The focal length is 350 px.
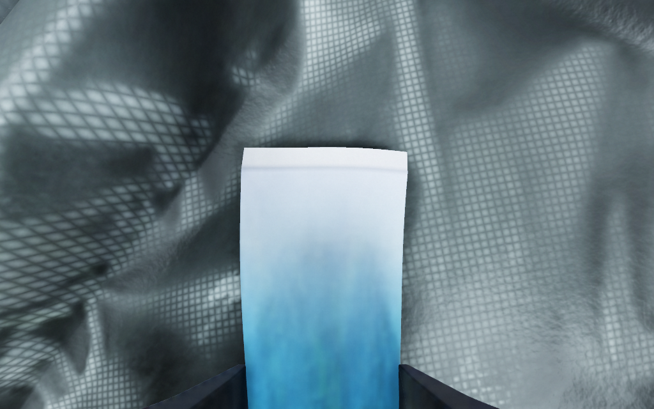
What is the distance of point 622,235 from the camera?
0.117 meters

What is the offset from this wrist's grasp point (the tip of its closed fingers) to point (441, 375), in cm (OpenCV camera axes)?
(4.0, 0.6, 1.7)

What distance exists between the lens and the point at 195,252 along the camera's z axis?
0.132 m

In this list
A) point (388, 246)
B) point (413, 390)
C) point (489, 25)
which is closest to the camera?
point (413, 390)

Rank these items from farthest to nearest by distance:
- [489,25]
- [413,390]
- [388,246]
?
[489,25]
[388,246]
[413,390]

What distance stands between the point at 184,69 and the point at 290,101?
0.042 meters

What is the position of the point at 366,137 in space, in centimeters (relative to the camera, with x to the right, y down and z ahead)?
(1.5, -2.5, 12.9)

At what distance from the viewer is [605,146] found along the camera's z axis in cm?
12.2

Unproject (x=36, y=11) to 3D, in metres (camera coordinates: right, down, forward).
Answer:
(-0.064, -0.043, 0.077)

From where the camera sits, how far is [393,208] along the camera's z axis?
11.0 cm

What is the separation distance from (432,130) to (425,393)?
0.288ft

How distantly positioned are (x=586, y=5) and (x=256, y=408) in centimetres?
17.2

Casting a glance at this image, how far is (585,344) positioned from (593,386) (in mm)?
14

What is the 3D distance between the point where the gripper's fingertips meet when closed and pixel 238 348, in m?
0.039

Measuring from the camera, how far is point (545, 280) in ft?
0.387

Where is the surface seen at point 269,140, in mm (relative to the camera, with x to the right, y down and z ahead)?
(-22, -25, 134)

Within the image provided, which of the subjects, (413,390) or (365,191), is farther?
(365,191)

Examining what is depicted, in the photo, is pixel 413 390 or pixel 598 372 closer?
pixel 413 390

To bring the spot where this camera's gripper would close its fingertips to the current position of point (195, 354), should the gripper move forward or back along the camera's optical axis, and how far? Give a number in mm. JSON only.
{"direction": "forward", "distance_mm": 26}

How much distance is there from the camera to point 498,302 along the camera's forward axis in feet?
0.388

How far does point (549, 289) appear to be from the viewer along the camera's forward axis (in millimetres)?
117

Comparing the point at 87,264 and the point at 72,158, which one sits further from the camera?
the point at 87,264

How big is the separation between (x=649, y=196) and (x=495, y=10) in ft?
0.280

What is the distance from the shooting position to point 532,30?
0.129m

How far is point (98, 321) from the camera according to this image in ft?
0.419

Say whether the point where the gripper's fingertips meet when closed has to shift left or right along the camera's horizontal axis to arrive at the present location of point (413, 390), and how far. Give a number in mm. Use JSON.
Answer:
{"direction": "right", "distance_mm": 21}
